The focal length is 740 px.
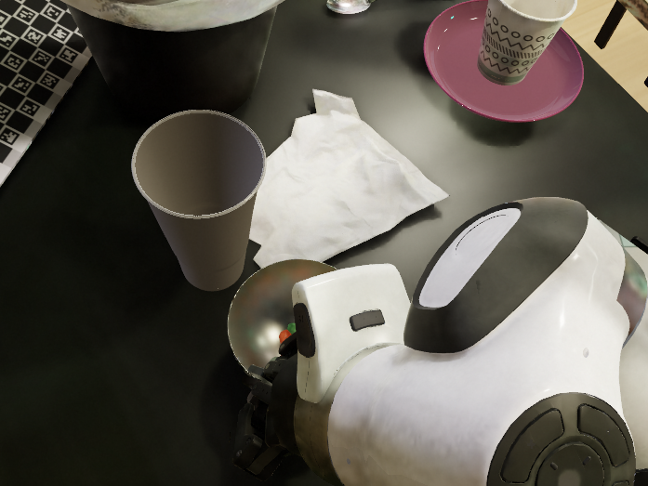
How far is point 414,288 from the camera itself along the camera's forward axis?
2.335 feet

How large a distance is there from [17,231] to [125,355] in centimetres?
16.7

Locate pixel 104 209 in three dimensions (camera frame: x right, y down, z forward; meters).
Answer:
(-0.214, -0.033, 0.724)

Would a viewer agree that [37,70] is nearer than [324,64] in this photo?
Yes

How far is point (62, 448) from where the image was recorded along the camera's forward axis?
2.003 ft

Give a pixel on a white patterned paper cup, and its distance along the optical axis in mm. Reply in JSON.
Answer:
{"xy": [507, 24], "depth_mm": 768}

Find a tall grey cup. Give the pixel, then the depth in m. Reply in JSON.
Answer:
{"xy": [191, 212], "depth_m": 0.672}

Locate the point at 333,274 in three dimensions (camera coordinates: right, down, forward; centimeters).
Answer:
(0.5, 1.8, 42.1)

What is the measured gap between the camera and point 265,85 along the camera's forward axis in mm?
819

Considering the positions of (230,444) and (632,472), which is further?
(230,444)

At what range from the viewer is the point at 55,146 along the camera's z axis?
75.5cm

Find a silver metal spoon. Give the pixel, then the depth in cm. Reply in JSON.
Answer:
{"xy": [337, 3], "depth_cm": 88.8}

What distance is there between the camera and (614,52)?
188.7 centimetres

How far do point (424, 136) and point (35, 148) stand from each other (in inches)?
15.92

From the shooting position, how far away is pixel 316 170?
2.492 ft

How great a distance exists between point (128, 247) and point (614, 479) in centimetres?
51.9

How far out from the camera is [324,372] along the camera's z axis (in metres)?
0.398

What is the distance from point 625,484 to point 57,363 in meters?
0.496

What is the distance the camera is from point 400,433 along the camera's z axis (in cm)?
32.3

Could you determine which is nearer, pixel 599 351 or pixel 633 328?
pixel 599 351

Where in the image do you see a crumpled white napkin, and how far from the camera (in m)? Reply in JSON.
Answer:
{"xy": [301, 200], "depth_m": 0.743}
